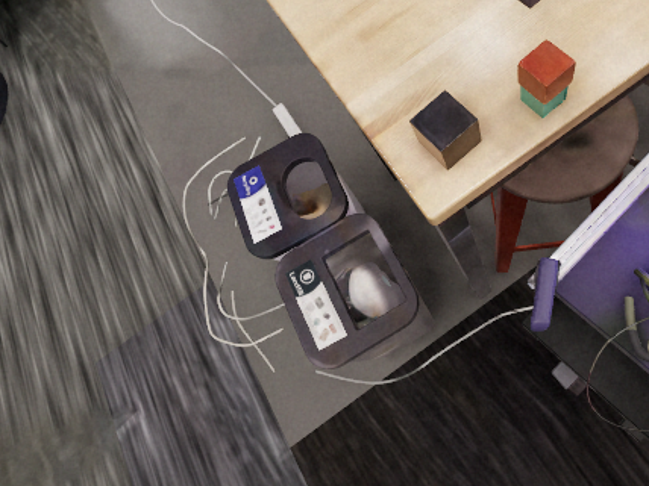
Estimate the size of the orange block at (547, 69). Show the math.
Actual span ≈ 6.5 cm
Edge pixels: (527, 90), (564, 53)
Span in pixels = sqrt((564 - 527)^2 + (90 - 53)^2) = 52 px
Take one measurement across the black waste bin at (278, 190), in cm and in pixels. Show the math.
Actual span ≈ 29.6 cm
Edge pixels: (238, 224), (336, 170)
Span in pixels = sqrt((336 - 238)^2 + (224 - 170)^2) = 112 px
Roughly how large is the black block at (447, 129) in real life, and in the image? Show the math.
Actual span ≈ 9.3 cm
Edge pixels: (424, 106), (470, 152)
Span in pixels = sqrt((470 - 424)^2 + (152 - 106)^2) = 65 px
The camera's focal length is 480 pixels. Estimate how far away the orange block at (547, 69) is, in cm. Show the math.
Distance = focal length * actual span / span in pixels = 480 * 6.5 / 52 = 60.0 cm
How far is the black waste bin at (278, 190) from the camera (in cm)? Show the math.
Distance = focal length * actual span / span in pixels = 480 * 29.6 / 112 = 126.9 cm
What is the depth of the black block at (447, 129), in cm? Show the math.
Distance = focal length * actual span / span in pixels = 480 * 9.3 / 65 = 68.7 cm
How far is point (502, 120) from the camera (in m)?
0.695
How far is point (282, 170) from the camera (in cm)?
130.9
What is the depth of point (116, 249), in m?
1.975
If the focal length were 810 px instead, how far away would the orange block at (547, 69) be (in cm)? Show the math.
Distance = focal length * actual span / span in pixels = 810 * 6.5 / 52 = 101.2 cm
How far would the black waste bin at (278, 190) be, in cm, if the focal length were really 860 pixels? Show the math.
Distance = focal length * actual span / span in pixels = 860 * 29.6 / 112 = 227.3 cm
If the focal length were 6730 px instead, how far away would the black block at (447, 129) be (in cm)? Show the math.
Distance = focal length * actual span / span in pixels = 6730 * 9.3 / 65 = 962.9 cm
